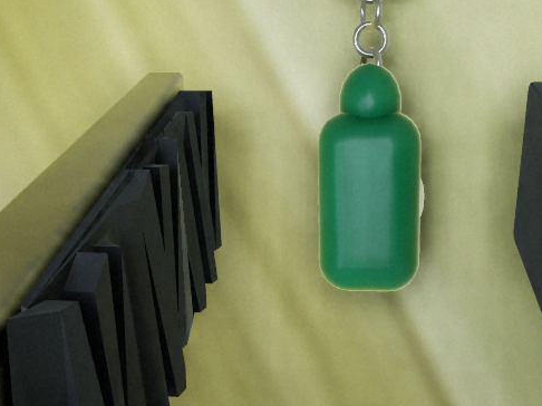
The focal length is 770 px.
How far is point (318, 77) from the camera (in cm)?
10.8
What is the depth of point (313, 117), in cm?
10.7
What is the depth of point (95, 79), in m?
0.108
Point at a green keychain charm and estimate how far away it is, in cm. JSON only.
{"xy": [355, 229], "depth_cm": 9.5}
